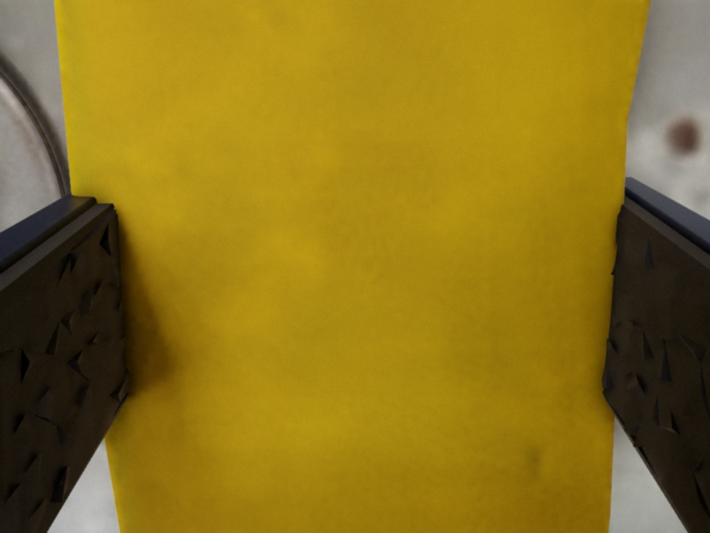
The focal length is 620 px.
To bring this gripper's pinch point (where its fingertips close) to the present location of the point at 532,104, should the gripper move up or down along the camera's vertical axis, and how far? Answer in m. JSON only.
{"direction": "up", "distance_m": 0.019}

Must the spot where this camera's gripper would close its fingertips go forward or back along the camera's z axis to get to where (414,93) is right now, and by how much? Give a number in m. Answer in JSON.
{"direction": "back", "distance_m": 0.018}

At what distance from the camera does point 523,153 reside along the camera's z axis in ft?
0.248

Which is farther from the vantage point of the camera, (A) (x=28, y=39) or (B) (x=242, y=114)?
(A) (x=28, y=39)

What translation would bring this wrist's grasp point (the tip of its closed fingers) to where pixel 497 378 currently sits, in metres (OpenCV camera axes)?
(0.017, 0.015, -0.010)

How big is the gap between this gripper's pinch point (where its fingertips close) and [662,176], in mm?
68

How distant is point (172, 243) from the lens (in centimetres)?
7.7

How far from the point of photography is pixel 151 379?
0.081 metres

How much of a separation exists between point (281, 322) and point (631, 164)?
80mm

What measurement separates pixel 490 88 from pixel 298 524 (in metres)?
0.062

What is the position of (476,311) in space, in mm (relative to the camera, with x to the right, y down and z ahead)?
(16, 6, 79)

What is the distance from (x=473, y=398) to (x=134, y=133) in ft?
0.177

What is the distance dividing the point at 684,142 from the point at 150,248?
101mm

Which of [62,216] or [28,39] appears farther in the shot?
[28,39]

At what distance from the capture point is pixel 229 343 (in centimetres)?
8.0

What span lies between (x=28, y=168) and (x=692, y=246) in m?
0.119

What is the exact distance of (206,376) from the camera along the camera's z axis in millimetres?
81

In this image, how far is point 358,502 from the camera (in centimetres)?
8.4

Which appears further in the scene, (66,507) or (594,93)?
(66,507)

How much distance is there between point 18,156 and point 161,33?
0.069 meters

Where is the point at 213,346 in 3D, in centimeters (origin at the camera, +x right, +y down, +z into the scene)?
(-1.8, 1.0, 8.0)

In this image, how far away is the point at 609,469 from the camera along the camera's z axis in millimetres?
84

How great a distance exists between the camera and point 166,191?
7.6cm

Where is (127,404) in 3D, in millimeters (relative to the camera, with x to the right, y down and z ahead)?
(-30, 18, 82)

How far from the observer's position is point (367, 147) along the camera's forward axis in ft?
0.247
